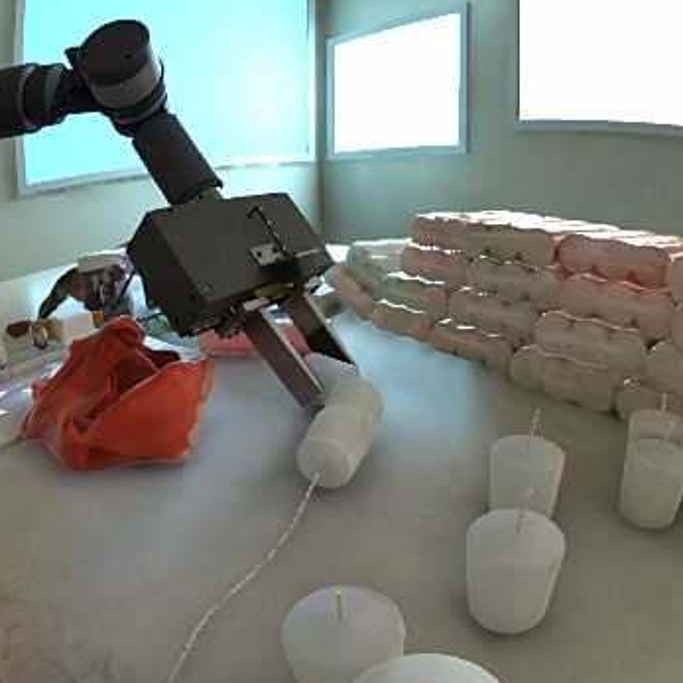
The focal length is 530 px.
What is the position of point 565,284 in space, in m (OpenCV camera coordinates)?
(0.177, -0.050, 0.396)

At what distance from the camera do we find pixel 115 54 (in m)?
0.345

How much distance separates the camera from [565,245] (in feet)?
1.313

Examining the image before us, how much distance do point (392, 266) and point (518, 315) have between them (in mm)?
218

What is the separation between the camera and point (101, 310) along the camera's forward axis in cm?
67.3

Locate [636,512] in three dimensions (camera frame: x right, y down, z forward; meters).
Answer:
(0.152, 0.086, 0.233)

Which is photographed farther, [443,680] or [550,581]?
[550,581]

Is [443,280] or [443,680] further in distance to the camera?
[443,280]

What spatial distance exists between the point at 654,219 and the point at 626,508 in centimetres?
169.0

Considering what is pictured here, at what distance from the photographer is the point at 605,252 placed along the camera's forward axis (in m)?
0.374

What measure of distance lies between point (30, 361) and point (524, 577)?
0.546m

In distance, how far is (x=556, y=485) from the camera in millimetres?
238

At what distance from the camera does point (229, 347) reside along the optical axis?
531 mm

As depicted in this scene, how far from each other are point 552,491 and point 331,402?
149mm

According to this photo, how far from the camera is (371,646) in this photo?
135mm

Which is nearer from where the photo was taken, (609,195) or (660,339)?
(660,339)

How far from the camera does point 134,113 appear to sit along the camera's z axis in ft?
1.304

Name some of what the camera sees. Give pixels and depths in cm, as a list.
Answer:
- crumpled red-orange bag [130, 422]: 32.3 cm
